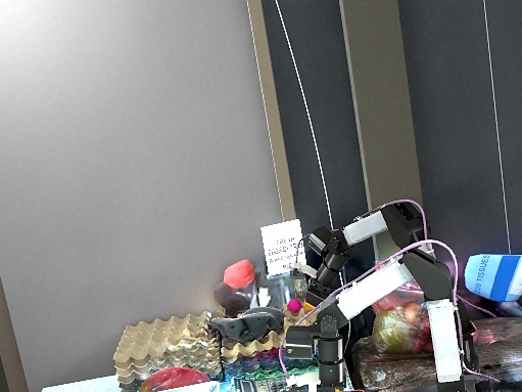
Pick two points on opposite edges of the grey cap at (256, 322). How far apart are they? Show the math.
Real span: about 20.1 cm
Opposite edges: (220, 333), (284, 315)
Span in the image = sqrt((284 - 220)^2 + (333 - 315)^2) = 66 px
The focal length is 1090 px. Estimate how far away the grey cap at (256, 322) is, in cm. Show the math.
Distance from the camera = focal length * real span / span in the image = 1090 * 20.1 / 66 = 332.0 cm
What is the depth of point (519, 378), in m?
3.13
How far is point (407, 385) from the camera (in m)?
3.12
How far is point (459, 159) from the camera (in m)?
3.47
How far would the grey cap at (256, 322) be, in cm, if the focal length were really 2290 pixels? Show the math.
Distance from the camera = focal length * real span / span in the image = 2290 * 20.1 / 66 = 697.4 cm
